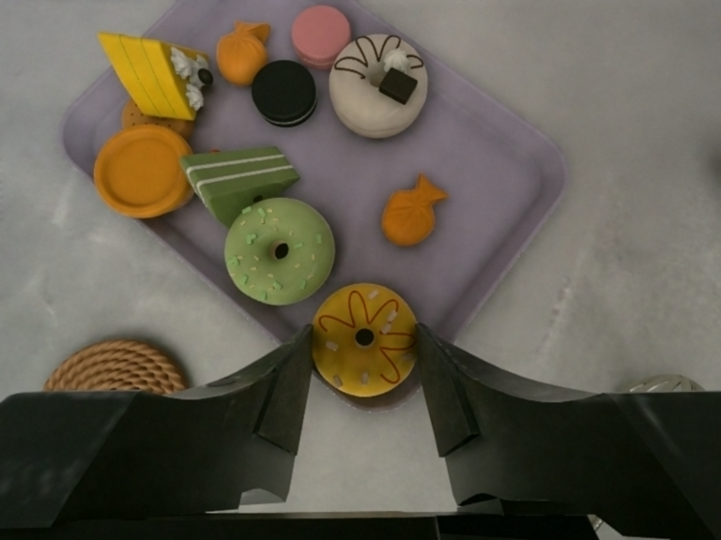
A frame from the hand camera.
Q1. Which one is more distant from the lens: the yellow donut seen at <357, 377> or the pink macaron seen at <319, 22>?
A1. pink macaron

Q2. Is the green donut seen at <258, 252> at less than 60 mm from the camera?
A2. No.

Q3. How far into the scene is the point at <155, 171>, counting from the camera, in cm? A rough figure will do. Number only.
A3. 15

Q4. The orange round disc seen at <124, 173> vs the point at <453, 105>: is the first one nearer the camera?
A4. Yes.

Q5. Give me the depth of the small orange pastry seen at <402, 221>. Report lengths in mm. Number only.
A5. 148

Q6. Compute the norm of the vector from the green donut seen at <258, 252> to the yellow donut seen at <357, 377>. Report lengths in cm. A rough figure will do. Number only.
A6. 9

